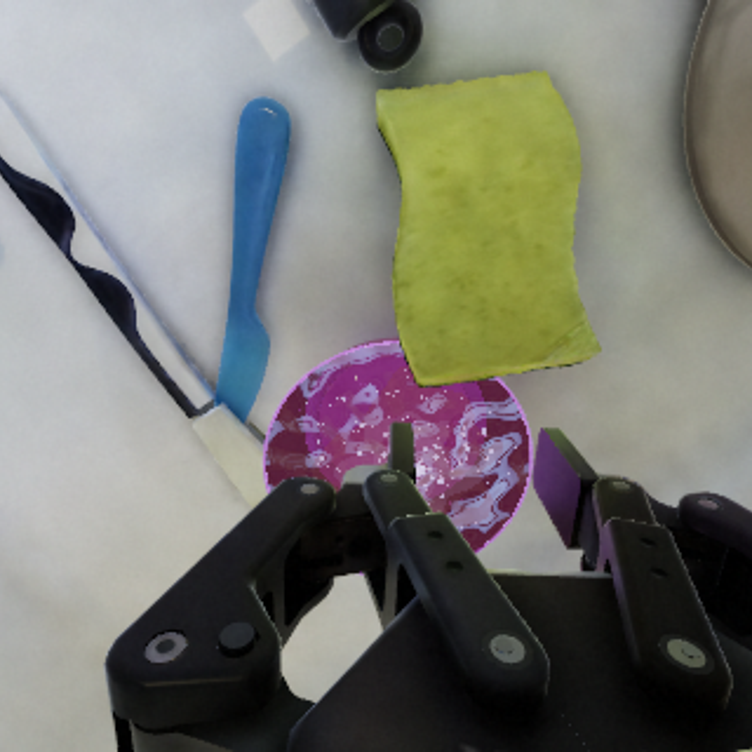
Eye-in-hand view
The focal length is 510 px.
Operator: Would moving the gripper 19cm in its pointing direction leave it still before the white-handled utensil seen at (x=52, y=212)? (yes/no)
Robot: No
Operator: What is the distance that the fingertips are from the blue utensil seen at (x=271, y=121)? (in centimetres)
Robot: Around 16cm
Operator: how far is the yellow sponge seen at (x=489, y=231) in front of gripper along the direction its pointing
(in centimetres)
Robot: Around 4cm
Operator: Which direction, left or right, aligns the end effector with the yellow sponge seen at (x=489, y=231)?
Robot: Right
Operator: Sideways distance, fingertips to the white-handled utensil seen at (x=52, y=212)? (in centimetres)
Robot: Left by 17cm
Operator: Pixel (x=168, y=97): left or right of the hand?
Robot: Left
